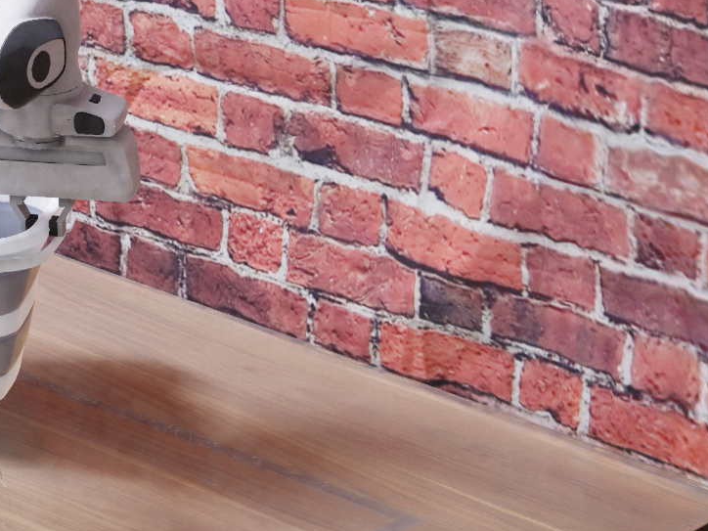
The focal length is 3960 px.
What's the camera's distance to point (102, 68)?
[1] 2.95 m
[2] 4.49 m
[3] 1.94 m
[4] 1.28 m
2
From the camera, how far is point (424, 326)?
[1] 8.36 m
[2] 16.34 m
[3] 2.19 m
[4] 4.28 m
4
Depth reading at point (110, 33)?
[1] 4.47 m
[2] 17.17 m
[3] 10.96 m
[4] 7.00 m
1
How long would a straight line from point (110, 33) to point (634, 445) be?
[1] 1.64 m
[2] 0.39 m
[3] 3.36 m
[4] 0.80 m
4
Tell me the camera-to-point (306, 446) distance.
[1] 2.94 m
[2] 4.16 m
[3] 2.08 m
2
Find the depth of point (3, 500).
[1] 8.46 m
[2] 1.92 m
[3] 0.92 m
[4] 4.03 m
4
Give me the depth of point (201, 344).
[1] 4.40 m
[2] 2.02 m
1
